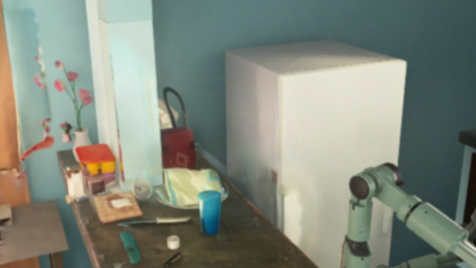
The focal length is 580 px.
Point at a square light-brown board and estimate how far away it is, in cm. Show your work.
Pixel: (126, 211)
Opposite edges: (97, 210), (137, 202)
Size in the image = √((137 − 97)² + (210 − 202)²) = 41 px
Physical size ≈ 15.0 cm
Distance = focal length × physical size / size in the image = 580 × 15.0 / 41 = 212.2 cm
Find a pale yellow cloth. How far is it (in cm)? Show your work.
Pixel: (179, 183)
Opposite edges: (165, 186), (221, 186)
Size in the image = 221 − 165 = 56 px
Physical size ≈ 20.8 cm
Distance = focal length × physical size / size in the image = 580 × 20.8 / 56 = 215.4 cm
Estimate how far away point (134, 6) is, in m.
2.048
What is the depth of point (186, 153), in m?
2.311
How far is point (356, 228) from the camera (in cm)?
120.2
